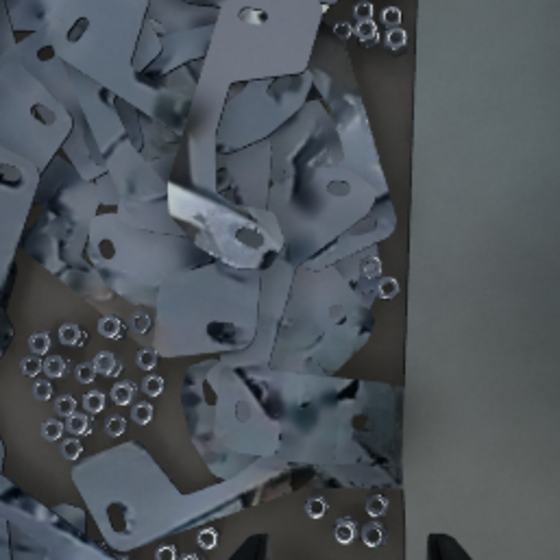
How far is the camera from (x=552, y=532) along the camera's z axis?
0.522 feet

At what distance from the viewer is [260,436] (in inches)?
6.87

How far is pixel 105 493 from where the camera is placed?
7.27 inches

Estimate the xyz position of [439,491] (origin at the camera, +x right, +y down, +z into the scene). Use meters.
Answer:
(0.048, 0.064, 0.167)

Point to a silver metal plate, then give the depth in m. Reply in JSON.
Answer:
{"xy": [290, 18], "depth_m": 0.193}

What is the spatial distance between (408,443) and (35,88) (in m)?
0.162

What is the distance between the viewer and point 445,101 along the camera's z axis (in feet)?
0.623

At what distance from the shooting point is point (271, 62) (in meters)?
0.191

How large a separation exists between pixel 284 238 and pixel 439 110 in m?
0.063

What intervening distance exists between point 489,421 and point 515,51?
0.116m

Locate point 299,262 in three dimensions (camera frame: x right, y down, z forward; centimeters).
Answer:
(0.7, -0.3, 18.2)

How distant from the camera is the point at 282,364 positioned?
0.589 ft

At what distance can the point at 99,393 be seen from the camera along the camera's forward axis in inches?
7.45

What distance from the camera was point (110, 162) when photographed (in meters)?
0.203
